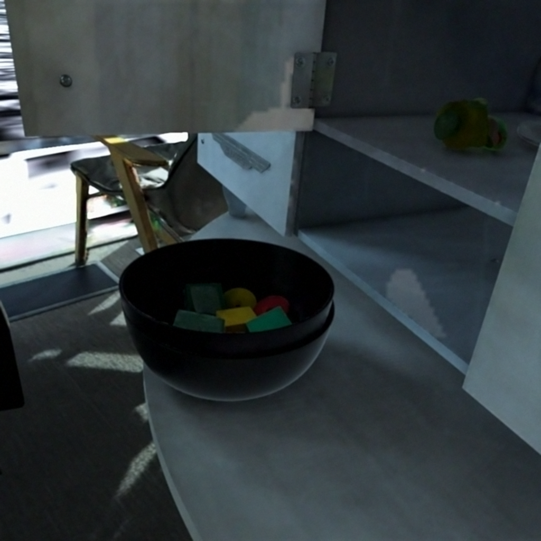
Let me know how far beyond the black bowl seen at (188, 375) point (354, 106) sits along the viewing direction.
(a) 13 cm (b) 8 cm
a

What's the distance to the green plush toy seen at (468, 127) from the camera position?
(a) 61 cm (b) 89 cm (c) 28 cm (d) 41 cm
d

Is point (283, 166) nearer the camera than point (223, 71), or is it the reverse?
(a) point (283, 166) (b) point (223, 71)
b

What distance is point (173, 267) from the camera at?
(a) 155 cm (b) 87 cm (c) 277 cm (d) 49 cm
d

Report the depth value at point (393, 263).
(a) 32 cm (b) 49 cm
b

